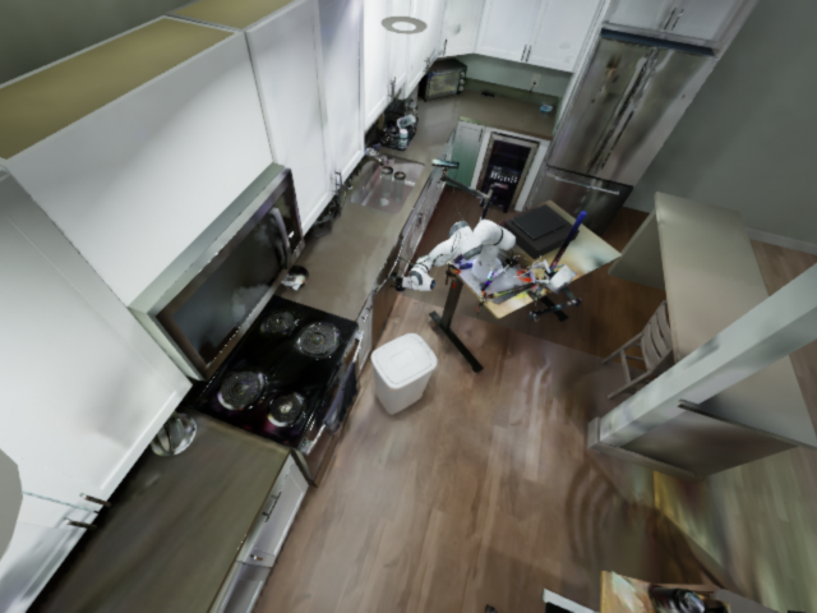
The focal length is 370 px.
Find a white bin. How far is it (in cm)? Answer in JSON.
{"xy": [398, 364], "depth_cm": 240.2}
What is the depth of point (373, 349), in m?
3.124
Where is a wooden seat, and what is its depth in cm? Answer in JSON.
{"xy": [663, 358], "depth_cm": 244.9}
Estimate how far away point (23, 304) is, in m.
0.790
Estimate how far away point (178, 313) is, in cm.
112.5
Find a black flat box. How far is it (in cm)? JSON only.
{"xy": [534, 226], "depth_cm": 274.9}
